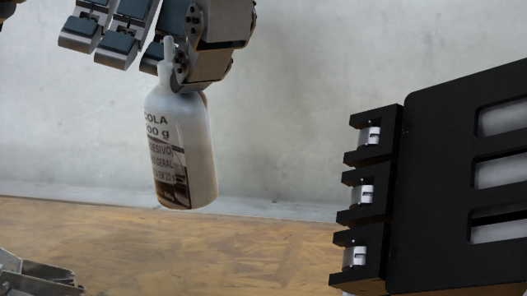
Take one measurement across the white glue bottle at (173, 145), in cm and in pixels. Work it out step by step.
Real size ≈ 4.9 cm
Endpoints: (149, 149), (212, 141)
Size in the image = √((212 - 149)² + (149 - 141)²) = 64 px
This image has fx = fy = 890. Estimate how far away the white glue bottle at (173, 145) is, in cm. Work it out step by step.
Depth = focal length × real size / size in the image = 890 × 4.9 / 64 = 68.1 cm
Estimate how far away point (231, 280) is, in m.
0.687
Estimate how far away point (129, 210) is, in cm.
85.7
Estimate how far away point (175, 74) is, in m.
0.636
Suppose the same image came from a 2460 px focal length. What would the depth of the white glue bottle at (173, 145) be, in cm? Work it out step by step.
Depth = focal length × real size / size in the image = 2460 × 4.9 / 64 = 188.3 cm
